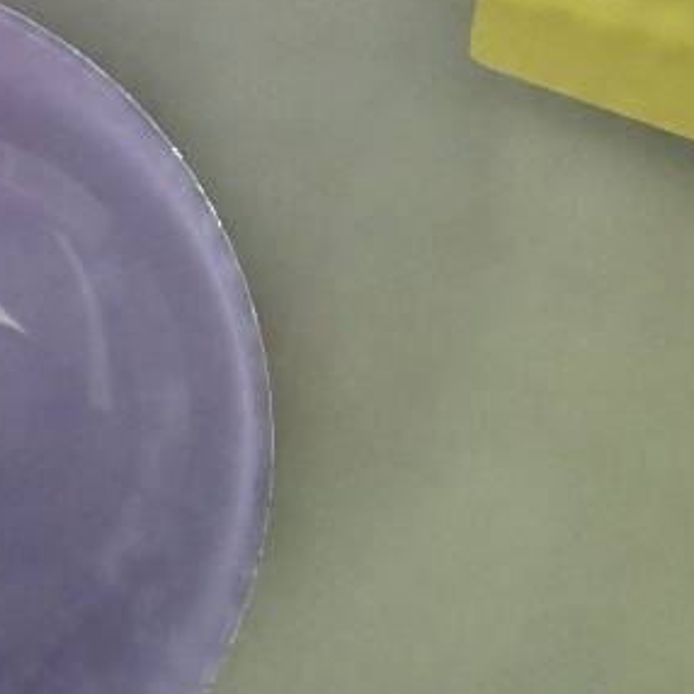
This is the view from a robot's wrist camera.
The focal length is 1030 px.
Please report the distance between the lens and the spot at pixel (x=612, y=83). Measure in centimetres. I'd say 15.3 cm.
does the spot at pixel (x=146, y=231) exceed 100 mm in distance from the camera yes
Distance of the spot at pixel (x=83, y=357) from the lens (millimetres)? It's roughly 192 mm from the lens.
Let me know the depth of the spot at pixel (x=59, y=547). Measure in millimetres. Maybe 191 mm.
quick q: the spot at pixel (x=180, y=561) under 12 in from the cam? yes
